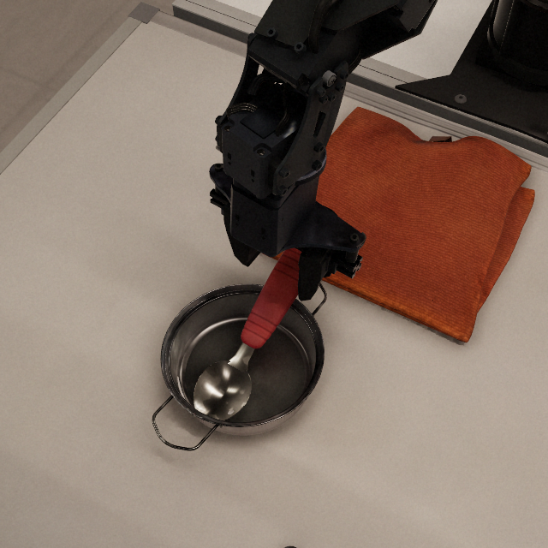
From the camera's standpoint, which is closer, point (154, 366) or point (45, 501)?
point (45, 501)

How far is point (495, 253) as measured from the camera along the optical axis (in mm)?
616

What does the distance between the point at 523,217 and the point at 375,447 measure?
206mm

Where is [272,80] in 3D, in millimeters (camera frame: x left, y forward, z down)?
(1, 433, -94)

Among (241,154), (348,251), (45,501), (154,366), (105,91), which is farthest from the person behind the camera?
(105,91)

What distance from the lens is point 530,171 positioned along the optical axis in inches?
25.79

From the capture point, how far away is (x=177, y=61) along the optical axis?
2.398ft

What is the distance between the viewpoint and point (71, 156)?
676 mm

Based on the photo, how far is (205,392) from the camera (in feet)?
1.831

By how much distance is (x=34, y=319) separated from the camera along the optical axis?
0.597 metres

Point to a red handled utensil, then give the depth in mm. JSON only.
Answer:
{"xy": [234, 391], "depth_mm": 559}

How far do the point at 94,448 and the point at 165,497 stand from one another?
0.056 meters

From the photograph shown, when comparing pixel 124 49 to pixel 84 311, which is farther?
pixel 124 49

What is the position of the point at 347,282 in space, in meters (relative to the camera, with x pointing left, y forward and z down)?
(-0.049, 0.599, 0.006)

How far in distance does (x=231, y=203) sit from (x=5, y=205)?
0.840 feet

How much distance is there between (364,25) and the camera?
1.328 ft

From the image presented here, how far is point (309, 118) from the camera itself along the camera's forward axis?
16.15 inches

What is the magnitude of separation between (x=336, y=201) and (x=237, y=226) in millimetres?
178
